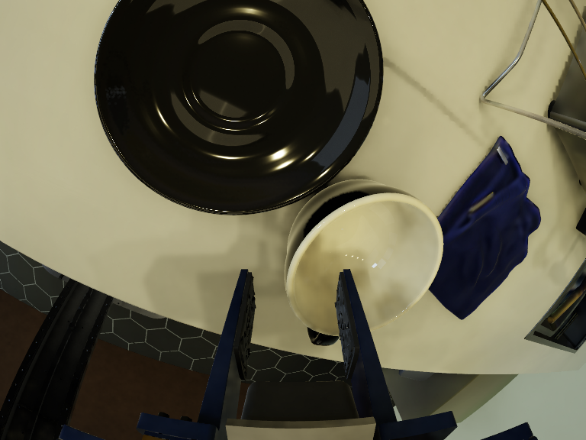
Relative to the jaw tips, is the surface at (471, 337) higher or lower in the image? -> Lower.
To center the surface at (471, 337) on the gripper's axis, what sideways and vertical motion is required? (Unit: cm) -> Right by 26.3cm; down by 21.3cm.
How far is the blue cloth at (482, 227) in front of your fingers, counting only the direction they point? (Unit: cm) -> About 9.1cm.
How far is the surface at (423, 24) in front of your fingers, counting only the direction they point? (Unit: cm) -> About 8.8cm.
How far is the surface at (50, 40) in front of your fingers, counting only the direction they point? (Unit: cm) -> About 4.6cm.
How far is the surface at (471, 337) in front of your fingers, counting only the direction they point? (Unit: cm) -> About 11.1cm.
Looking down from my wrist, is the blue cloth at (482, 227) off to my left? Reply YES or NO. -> NO.
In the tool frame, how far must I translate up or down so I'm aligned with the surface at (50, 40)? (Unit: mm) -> Up by 156mm.
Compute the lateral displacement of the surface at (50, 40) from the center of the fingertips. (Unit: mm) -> Left by 165mm.
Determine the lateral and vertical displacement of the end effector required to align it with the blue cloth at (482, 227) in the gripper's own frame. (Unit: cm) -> Right by 18.2cm; down by 1.4cm.
